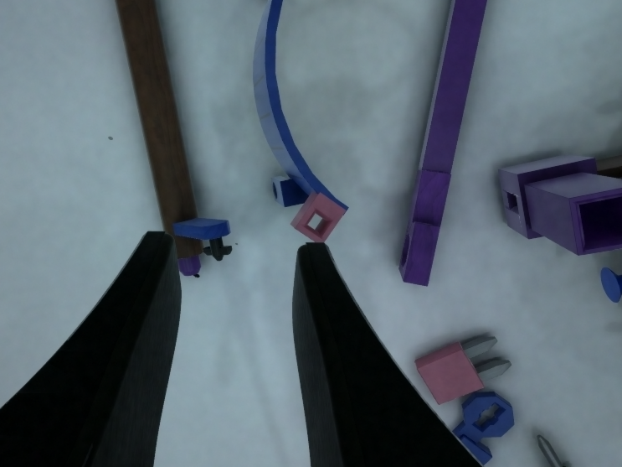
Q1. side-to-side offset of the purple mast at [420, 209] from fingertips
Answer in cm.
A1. 10.0 centimetres right to line up with the purple mast at [420, 209].

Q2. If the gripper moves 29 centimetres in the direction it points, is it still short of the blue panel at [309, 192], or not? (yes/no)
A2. no

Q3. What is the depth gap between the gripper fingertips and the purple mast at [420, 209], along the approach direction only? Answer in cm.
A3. Still 13.0 centimetres.

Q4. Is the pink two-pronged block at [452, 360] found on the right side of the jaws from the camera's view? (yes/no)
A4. yes

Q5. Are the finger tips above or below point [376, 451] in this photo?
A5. The finger tips appear above point [376, 451] in the photo.

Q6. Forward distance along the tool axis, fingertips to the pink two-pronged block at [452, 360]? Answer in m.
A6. Close to 0.086 metres.

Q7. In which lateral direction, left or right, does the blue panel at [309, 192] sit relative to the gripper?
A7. From what I can see, right.

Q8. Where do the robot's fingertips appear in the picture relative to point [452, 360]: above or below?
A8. The robot's fingertips appear above point [452, 360] in the picture.

